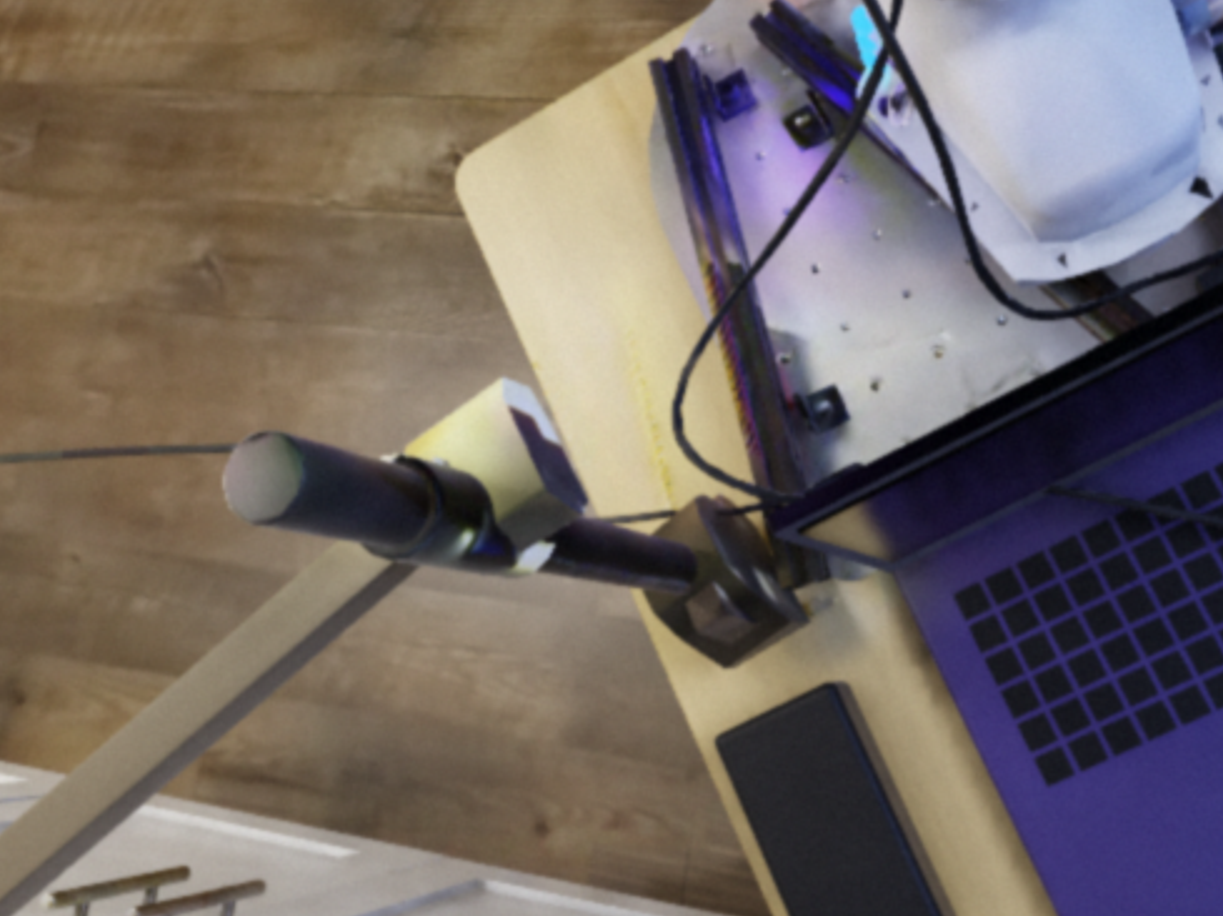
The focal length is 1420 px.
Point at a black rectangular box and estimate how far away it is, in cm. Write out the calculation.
Pixel: (891, 902)
Opposite edges: (767, 865), (905, 805)
Apparent size = √((905 − 767)² + (865 − 805)²) = 150 px
True size ≈ 8.1 cm
Depth = focal length × true size ÷ apparent size = 1420 × 8.1 ÷ 150 = 76.7 cm
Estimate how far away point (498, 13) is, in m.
1.792
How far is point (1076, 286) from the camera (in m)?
0.768
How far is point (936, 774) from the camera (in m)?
0.778
